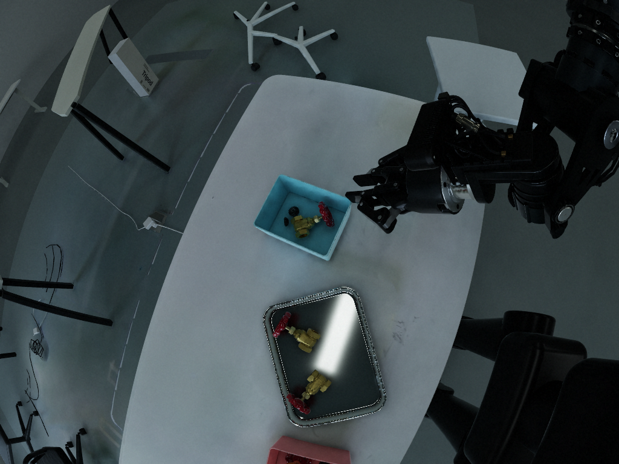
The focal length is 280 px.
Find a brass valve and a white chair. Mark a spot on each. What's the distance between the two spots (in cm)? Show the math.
Brass valve: pixel (299, 226), depth ≈ 49.2 cm
White chair: pixel (278, 38), depth ≈ 166.8 cm
Offset in the image plane ≈ 142.2 cm
Depth offset = 166.8 − 49.2 = 117.6 cm
Straight-line distance = √(offset in the image plane² + depth offset²) = √(142.2² + 117.6²) = 184.5 cm
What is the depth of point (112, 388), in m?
1.228
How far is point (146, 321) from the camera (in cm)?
131.5
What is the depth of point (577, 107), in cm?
12.4
